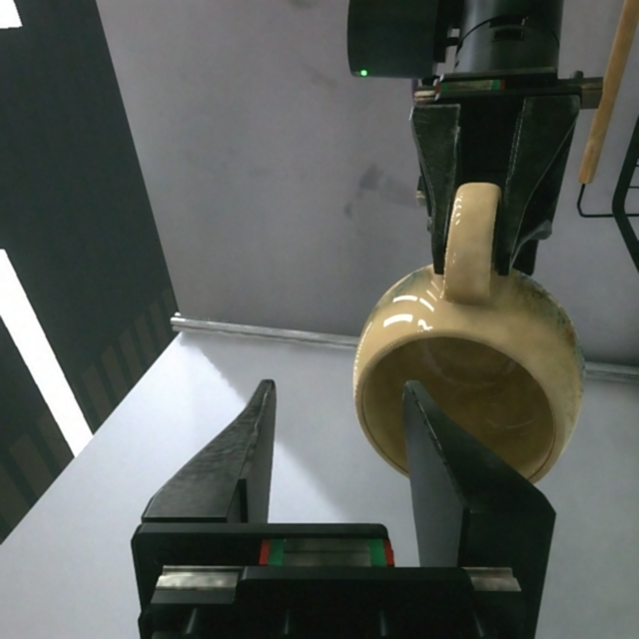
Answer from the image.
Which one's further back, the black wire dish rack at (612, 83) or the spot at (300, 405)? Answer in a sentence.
Comparing how far the black wire dish rack at (612, 83) and the spot at (300, 405) are from the camera, the farther is the spot at (300, 405).
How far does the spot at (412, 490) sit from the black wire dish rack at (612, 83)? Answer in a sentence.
The estimated distance from the spot at (412, 490) to the black wire dish rack at (612, 83) is 59.7 cm.
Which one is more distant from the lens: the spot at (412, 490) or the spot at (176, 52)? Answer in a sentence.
Of the spot at (412, 490) and the spot at (176, 52), the more distant from the viewpoint is the spot at (176, 52).
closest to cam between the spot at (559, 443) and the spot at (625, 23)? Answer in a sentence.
For the spot at (559, 443) versus the spot at (625, 23), closer to the camera is the spot at (559, 443).
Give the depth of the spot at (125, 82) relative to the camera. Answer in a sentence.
The camera sees the spot at (125, 82) at a depth of 81.6 cm.
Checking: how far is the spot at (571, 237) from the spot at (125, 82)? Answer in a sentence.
Measured in 3D, the distance from the spot at (571, 237) to the spot at (125, 82) is 77.5 cm.
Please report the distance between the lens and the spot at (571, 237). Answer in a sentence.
The distance from the camera to the spot at (571, 237) is 77.0 cm.
